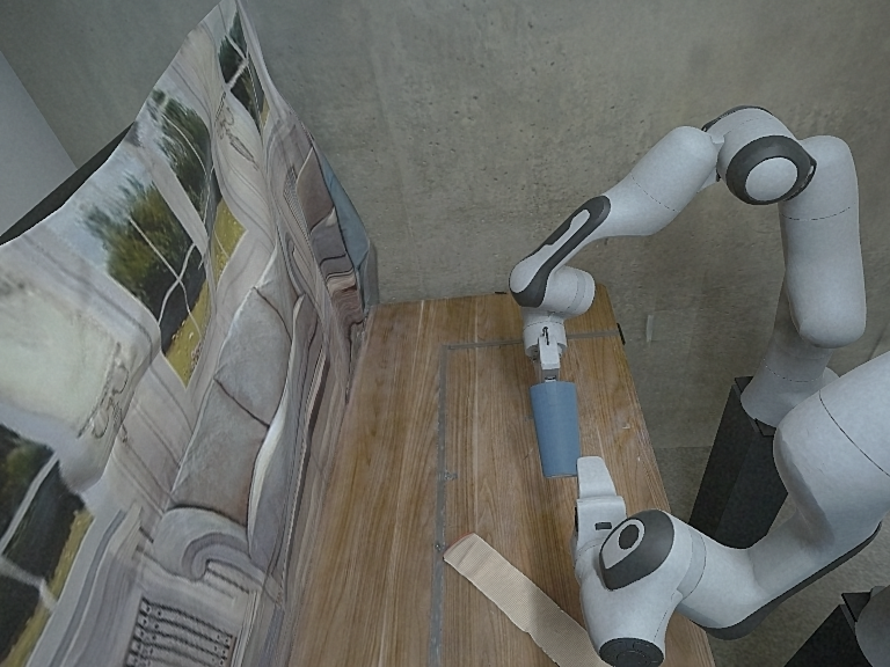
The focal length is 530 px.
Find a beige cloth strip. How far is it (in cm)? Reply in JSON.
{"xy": [545, 631], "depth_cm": 94.7}
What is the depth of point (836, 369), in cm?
180.7
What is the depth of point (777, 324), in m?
1.080
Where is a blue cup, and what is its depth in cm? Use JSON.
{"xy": [559, 423], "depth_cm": 97.3}
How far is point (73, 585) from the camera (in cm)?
50.7
